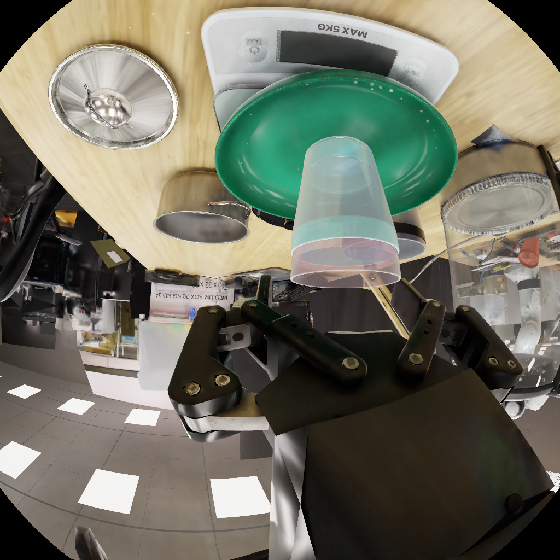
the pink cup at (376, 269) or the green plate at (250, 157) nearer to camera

Going with the pink cup.

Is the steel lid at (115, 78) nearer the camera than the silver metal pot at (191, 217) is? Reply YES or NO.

YES

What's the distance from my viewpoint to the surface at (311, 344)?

0.080 m or so.

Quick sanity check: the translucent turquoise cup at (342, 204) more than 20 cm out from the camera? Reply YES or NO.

NO

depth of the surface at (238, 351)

I'd say 0.997 m.

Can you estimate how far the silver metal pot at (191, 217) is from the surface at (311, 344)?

roughly 0.305 m

